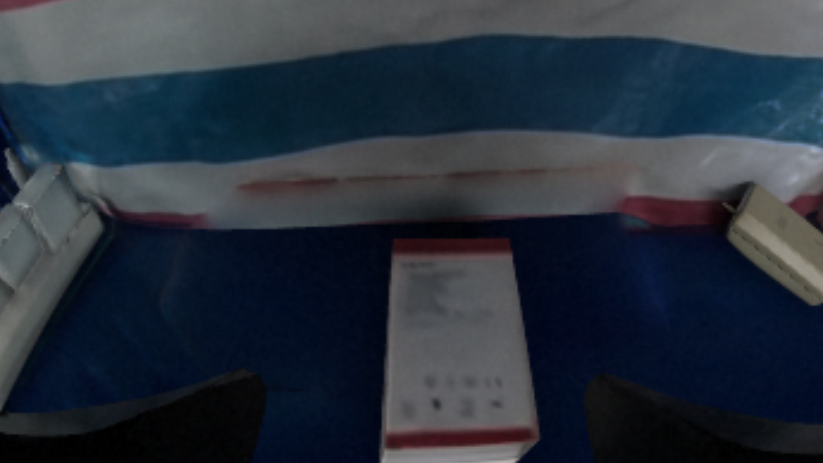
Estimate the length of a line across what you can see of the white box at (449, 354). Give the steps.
Real size ~ 7.0 cm
Endpoints: (386, 354), (527, 354)
Size in pixels = 527 - 386 = 141 px
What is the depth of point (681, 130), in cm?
30.6
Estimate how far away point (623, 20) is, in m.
0.245
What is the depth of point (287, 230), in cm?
34.2
